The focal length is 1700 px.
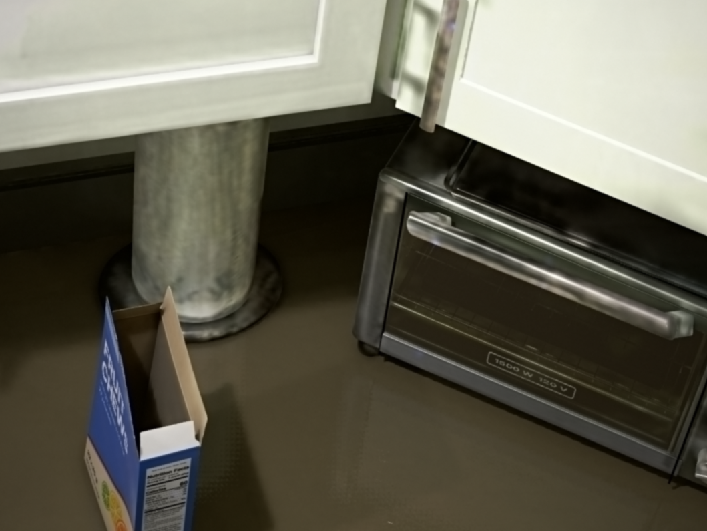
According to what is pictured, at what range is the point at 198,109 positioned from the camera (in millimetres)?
1460

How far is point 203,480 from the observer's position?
175.8cm

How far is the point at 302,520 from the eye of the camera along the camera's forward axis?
173.7 cm

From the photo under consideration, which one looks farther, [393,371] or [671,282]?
[393,371]

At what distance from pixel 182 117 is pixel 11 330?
0.51 meters

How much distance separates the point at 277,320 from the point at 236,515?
0.27 m

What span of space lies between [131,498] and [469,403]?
1.461 ft

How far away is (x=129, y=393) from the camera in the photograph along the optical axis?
5.579 ft

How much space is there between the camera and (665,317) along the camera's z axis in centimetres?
160.3

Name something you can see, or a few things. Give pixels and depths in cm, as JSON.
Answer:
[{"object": "blue box", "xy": [143, 501], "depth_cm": 154.5}]

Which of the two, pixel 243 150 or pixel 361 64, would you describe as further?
pixel 243 150

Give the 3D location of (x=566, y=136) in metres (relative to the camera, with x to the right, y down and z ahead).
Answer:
(0.182, -0.110, 1.452)

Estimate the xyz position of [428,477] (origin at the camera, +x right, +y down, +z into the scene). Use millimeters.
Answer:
(80, 224, 1793)

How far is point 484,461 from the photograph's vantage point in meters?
1.82

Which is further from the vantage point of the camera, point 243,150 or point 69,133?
point 243,150

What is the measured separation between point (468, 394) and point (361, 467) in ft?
0.53

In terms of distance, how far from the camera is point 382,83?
5.038 feet

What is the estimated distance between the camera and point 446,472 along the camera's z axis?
5.904 ft
